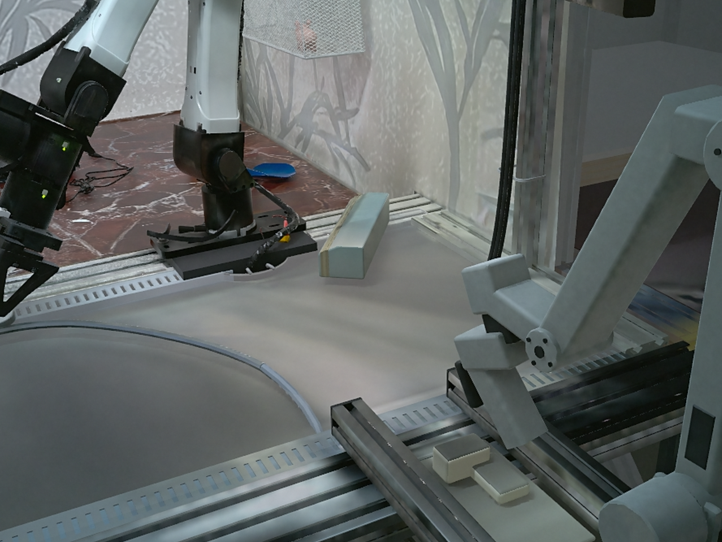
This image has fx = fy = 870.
The distance between the camera and the white mesh basket at (343, 52) comes out to 132.9 centimeters.
The light blue rectangular block at (367, 220) sits 110.8 centimeters from the camera.
From where the picture was taken, the power cord at (85, 187) is about 134.8 centimeters away.
Checking the surface at (473, 370) against the surface at (129, 175), the one with less depth is the surface at (473, 370).
Measured from the camera, the surface at (639, 383) is 83.3 centimeters away.
In the depth comparison of the surface at (179, 253) and the surface at (251, 489), the closer one is the surface at (251, 489).
